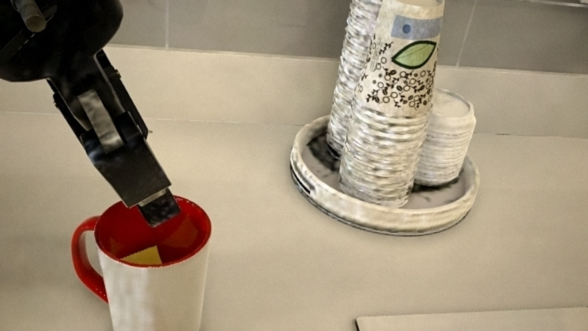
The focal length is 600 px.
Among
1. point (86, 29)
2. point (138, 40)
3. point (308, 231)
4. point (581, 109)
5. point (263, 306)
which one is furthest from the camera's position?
point (581, 109)

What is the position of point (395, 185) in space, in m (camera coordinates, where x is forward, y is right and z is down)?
(0.675, 0.114, 0.023)

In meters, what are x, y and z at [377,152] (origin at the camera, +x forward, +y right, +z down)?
(0.648, 0.090, -0.014)

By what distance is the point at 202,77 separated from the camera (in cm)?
79.5

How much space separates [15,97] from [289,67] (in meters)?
0.36

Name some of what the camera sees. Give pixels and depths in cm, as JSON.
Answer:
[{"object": "white round cup tray", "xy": [322, 168], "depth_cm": 75.0}]

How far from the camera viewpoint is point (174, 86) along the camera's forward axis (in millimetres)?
799

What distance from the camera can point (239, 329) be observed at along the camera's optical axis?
0.54 metres

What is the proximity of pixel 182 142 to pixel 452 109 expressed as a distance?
344 mm

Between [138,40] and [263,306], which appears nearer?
[263,306]

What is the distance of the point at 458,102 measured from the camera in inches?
29.30

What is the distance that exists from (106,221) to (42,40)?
0.756 feet

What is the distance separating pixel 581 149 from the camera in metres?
0.90

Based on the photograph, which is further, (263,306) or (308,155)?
(308,155)

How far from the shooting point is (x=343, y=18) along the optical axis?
2.571ft

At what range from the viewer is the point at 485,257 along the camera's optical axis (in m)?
0.66

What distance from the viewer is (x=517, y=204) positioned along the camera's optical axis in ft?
2.48

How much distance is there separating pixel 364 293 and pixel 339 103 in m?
0.25
